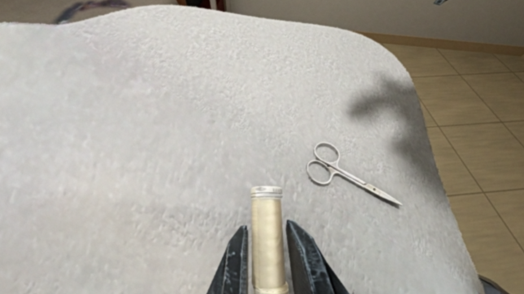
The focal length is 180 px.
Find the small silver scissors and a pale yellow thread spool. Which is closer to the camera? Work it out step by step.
Small silver scissors: at (376, 190), depth ≈ 15.3 cm
Pale yellow thread spool: at (265, 290), depth ≈ 8.0 cm
Compare the depths: 8.0 < 15.3
Closer to the camera: pale yellow thread spool
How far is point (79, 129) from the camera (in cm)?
16.9
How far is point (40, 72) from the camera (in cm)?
17.5
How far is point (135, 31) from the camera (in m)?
0.202
